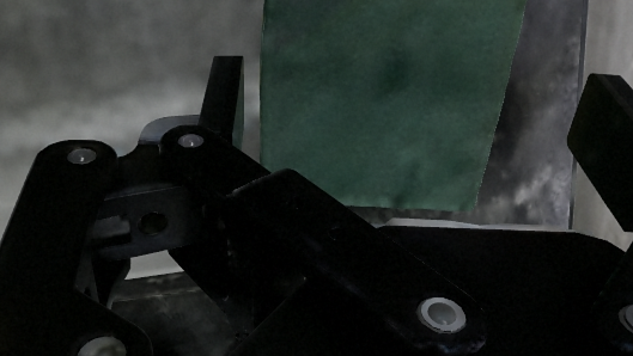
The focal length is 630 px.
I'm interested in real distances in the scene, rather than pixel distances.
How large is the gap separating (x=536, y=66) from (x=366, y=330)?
142 millimetres

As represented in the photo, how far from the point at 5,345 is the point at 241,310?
4.2cm

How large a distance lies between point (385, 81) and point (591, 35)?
107.9cm

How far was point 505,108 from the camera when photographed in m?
0.21

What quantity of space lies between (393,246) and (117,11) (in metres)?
0.28

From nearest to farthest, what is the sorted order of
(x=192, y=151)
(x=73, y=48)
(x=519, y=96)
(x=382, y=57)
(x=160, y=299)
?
1. (x=192, y=151)
2. (x=382, y=57)
3. (x=519, y=96)
4. (x=160, y=299)
5. (x=73, y=48)

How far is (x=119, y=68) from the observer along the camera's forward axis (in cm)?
34.4

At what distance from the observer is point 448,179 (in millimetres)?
199

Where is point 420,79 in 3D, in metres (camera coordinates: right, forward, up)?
(0.029, 0.178, 0.028)

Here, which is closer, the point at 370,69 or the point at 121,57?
the point at 370,69

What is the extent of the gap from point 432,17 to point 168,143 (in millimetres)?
88

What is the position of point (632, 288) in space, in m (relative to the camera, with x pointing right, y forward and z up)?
(0.041, 0.085, -0.015)

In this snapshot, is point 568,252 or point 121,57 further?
point 121,57

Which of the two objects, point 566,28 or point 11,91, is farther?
point 11,91

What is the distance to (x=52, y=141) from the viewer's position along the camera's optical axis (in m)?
0.36

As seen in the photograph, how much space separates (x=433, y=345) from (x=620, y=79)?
109 millimetres

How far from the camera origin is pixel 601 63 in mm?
1158

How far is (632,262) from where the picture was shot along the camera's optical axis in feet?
0.29

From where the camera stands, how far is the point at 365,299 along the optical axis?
0.263 ft

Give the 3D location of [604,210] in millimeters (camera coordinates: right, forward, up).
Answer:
(606, 1353, -69)

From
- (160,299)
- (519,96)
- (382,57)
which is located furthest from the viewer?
(160,299)

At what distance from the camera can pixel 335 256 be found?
8.5cm

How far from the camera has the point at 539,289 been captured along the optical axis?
0.09 metres
